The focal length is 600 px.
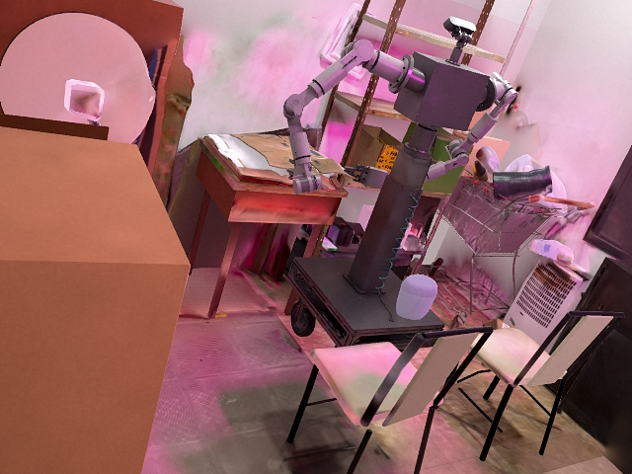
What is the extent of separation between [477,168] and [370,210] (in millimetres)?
712

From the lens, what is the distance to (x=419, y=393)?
6.883 ft

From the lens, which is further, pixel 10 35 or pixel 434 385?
pixel 10 35

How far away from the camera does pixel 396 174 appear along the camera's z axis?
9.100 ft

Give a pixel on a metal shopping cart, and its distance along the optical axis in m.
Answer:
(482, 234), 3.661 m

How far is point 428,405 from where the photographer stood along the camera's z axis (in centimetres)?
229.1

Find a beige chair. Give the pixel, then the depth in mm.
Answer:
[506, 356], 2813 mm

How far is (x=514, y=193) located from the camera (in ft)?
11.584

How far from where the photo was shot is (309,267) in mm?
3037

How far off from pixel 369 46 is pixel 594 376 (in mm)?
2116

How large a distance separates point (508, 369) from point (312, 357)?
960 mm

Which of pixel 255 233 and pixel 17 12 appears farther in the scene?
pixel 255 233

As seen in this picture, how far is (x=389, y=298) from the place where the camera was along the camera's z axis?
9.851ft

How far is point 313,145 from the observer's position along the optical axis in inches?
133.36

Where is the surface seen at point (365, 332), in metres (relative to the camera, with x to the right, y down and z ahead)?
(0.223, 0.426, 2.688)

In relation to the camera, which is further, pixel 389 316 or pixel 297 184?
pixel 389 316

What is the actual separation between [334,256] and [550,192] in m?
1.309

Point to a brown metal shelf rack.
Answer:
(365, 104)

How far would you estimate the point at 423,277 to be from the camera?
2.184m

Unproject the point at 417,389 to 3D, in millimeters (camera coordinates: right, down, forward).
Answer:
(349, 526, 2071)
